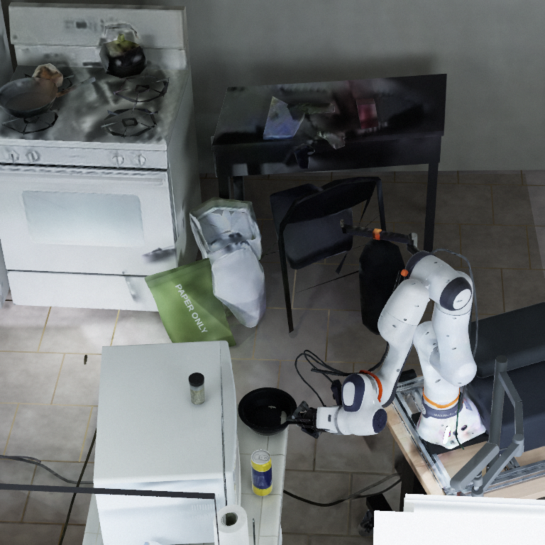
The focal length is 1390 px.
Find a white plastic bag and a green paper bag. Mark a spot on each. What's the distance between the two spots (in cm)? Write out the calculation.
White plastic bag: at (245, 299), depth ~ 573.4 cm
Green paper bag: at (182, 284), depth ~ 560.0 cm
Difference in the image plane ~ 25.7 cm
Depth difference = 573.4 - 560.0 = 13.4 cm
Distance = sqrt(difference in the image plane**2 + depth difference**2) = sqrt(25.7**2 + 13.4**2) = 29.0 cm
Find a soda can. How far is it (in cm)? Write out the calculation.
Pixel: (260, 460)
Edge pixels: (251, 473), (271, 472)
Size in the image = sqrt((271 - 251)**2 + (473 - 472)**2) = 20 px
Actual size ~ 5.9 cm
Depth = focal length * actual size / size in the image = 1390 * 5.9 / 20 = 410.1 cm
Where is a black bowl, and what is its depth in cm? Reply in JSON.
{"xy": [251, 404], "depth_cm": 433.1}
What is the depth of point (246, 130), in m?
5.806
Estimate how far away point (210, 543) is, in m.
3.957
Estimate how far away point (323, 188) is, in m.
5.503
